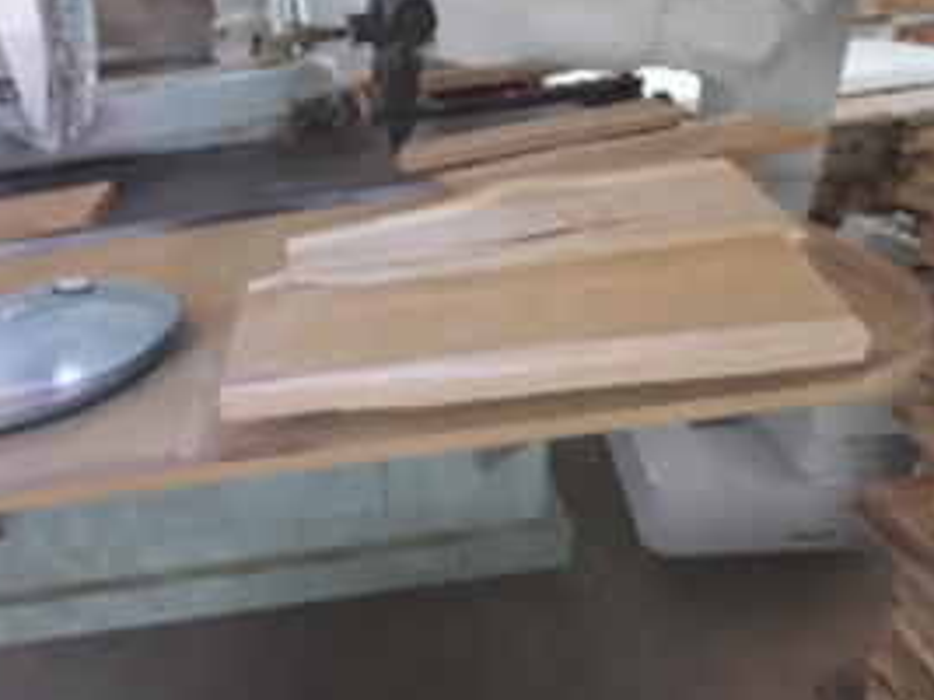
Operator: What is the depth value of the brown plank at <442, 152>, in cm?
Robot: 104.1
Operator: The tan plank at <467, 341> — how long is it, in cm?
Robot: 47.1
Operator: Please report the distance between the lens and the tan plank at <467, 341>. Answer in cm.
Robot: 51.9
